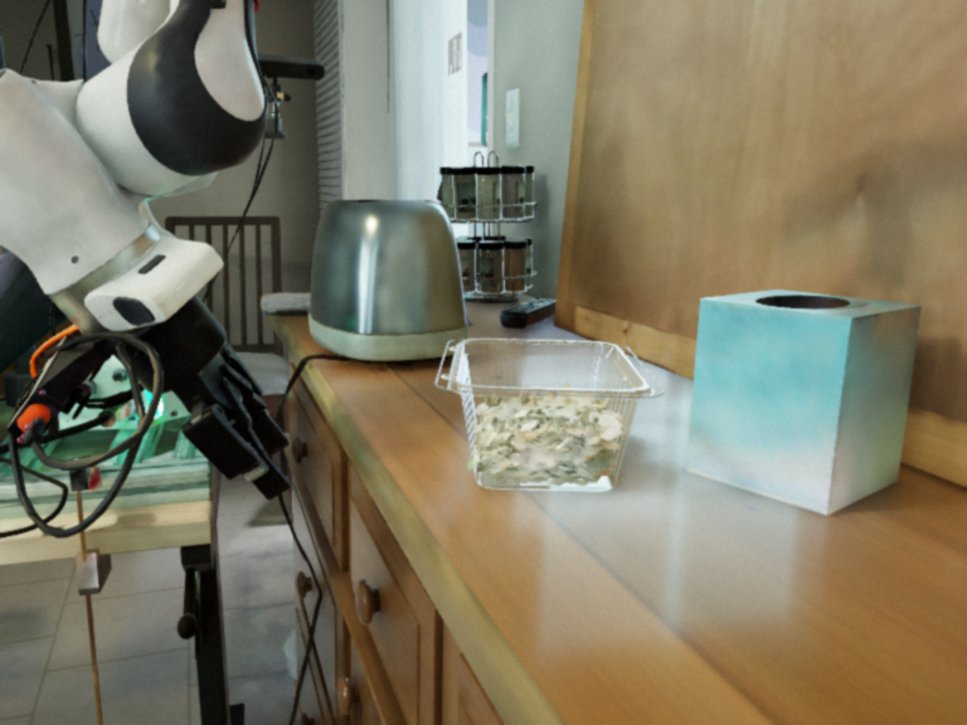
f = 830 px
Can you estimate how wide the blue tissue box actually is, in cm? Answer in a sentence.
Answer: The true width of the blue tissue box is 14.9 cm.
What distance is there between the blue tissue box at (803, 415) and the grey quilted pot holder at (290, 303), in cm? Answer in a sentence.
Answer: As the crow flies, the blue tissue box at (803, 415) to the grey quilted pot holder at (290, 303) is 98.9 cm.
